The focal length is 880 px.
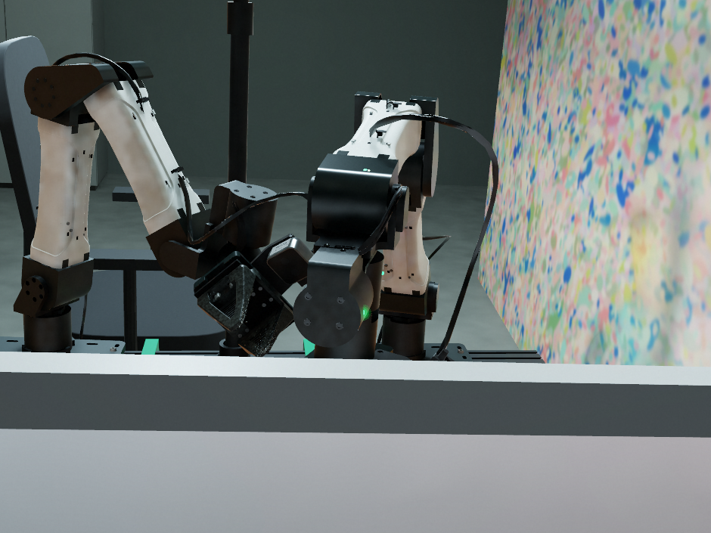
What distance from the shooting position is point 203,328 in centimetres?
211.3

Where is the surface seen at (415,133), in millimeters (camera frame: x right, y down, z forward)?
(65, -143, 945)

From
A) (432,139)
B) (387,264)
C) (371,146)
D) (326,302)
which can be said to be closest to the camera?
(326,302)

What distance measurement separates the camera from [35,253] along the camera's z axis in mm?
1167

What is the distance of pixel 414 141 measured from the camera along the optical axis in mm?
947

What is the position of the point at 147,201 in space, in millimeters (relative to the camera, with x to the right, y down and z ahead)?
(-249, -78, 1065)

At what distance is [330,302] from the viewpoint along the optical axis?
714mm

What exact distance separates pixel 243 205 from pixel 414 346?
1.249 feet

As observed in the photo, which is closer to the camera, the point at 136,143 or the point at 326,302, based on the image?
the point at 326,302

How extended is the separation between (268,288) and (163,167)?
8.66 inches

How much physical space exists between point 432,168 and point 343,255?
11.58 inches

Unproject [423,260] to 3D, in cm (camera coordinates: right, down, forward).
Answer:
(9.1, -0.8, 117.6)

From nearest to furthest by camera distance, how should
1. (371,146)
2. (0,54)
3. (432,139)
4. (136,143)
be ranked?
(371,146)
(432,139)
(136,143)
(0,54)

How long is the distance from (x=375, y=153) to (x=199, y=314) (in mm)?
1462

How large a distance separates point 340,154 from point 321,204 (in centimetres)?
6.7

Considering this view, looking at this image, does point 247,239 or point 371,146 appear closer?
point 371,146

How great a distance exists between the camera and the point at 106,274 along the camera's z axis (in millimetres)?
2436

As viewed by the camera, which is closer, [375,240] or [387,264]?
[375,240]

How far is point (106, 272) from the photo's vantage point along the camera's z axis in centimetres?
244.8

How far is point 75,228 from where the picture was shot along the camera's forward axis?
116.0 centimetres

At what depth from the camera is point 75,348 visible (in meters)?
1.252

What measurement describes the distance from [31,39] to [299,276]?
147.2 cm

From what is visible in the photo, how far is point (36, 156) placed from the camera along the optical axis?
2.027m
